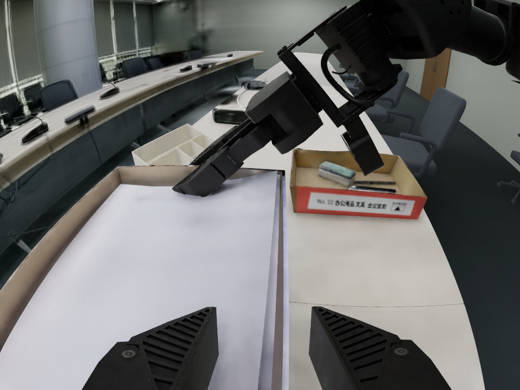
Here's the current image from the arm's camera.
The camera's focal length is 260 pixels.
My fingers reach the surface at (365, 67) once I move 100 mm right, 192 mm up and 93 mm forward.
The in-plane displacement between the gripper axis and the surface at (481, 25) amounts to 273 mm right and 280 mm up.
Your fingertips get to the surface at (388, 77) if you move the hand 127 mm right, 188 mm up and 99 mm forward.
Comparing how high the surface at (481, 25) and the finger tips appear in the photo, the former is higher.
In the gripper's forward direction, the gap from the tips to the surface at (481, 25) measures 63 mm.
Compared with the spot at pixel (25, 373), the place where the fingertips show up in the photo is higher.
